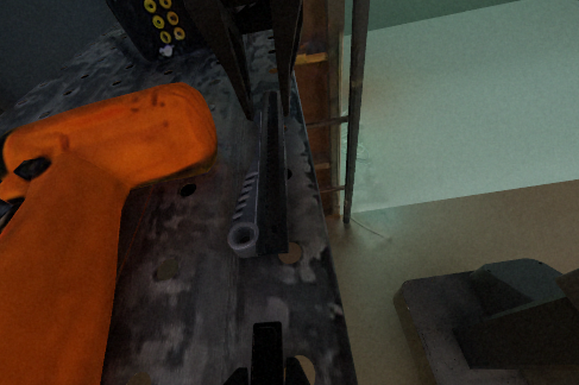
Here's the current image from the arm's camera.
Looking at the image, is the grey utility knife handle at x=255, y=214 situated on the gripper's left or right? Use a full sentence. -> Aligning the TCP with the grey utility knife handle at x=255, y=214 requires a shift to the left.
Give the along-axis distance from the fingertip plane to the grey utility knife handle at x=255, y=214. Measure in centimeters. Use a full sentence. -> To be level with the grey utility knife handle at x=255, y=214, the gripper must still advance 6.1 centimeters.
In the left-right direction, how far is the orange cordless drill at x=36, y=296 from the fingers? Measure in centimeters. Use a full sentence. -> The side-to-side move that centers the gripper on the orange cordless drill at x=36, y=296 is 8.4 centimeters to the left.
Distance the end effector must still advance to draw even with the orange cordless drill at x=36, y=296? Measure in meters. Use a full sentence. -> Depth-wise, along the approach, the orange cordless drill at x=36, y=296 lies in front of the fingers by 0.015 meters.
